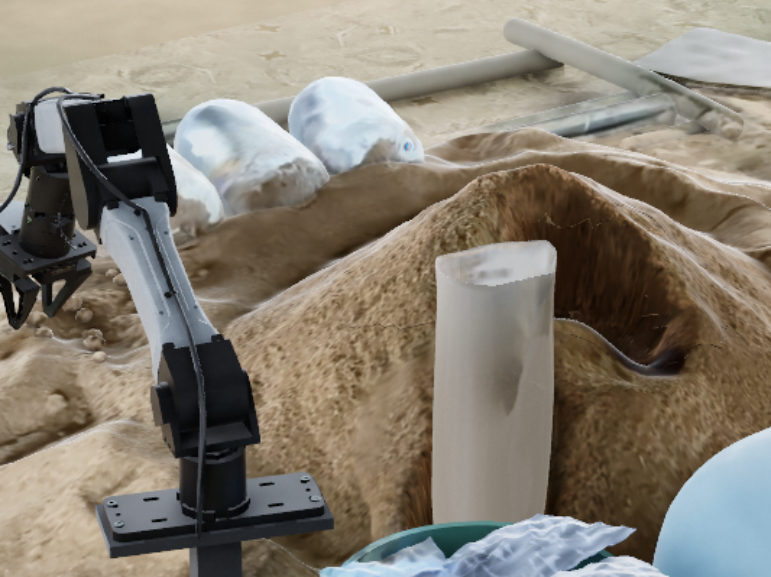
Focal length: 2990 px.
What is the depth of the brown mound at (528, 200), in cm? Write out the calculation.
Physical size ~ 6.0 cm
Edges: (526, 166), (530, 222)
Apparent size = sqrt((530 - 526)**2 + (222 - 166)**2) = 56 px
Distance from the camera = focal length * physical size / apparent size = 2990 * 6.0 / 56 = 320.4 cm
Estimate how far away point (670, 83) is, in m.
3.990
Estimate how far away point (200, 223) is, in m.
3.493
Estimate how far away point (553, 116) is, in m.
3.958
